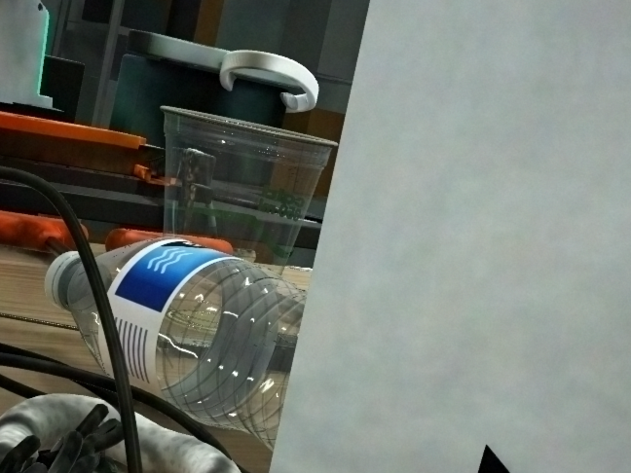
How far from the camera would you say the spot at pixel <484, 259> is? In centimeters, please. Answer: 32.8 centimeters.
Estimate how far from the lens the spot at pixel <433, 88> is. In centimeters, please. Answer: 35.4 centimeters.
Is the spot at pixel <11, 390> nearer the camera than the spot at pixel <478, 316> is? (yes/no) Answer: No.
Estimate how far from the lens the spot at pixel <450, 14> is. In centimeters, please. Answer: 35.1 centimeters.
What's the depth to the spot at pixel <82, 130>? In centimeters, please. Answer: 101.3 centimeters.
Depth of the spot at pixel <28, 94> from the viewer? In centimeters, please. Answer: 109.2 centimeters.
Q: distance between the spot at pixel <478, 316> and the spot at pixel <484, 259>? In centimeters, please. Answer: 1.5 centimeters.
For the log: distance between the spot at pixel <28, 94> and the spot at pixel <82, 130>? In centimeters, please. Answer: 10.6 centimeters.
